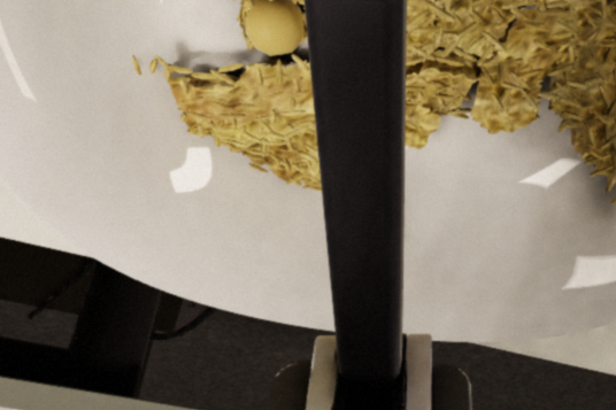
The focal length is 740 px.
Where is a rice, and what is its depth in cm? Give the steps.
Position in the image: (509, 90)
Opposite edges: (505, 62), (509, 131)
Size in the image = sqrt((509 - 505)^2 + (131 - 62)^2) = 69 px
Actual size: about 1.9 cm
Depth = focal length * actual size / size in the image = 740 * 1.9 / 69 = 20.4 cm
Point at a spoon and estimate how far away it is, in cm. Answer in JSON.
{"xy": [369, 25], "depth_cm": 8.8}
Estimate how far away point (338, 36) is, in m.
0.090
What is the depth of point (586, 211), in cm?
22.6
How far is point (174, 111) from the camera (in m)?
0.203
